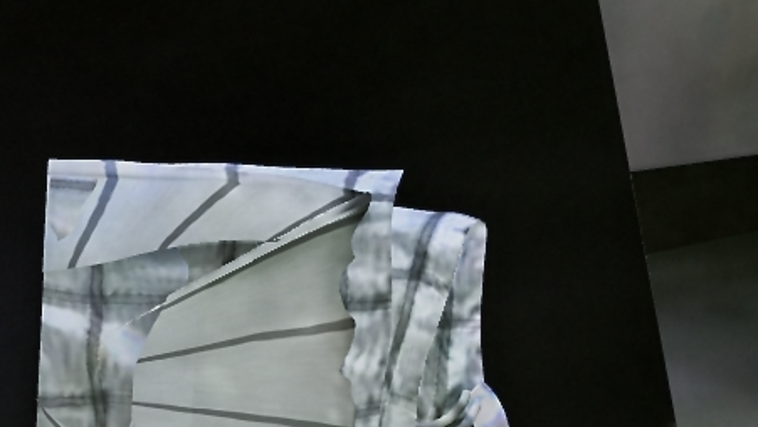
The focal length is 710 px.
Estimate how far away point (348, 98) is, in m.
0.23
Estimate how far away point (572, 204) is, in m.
0.23
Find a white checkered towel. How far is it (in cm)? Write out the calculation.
Pixel: (320, 350)
Edges: (38, 394), (504, 412)
Size in the image = √((504 − 38)² + (412 − 394)²) = 466 px
Physical size ≈ 14.8 cm
Depth = focal length × physical size / size in the image = 710 × 14.8 / 466 = 22.5 cm
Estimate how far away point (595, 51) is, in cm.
22.5
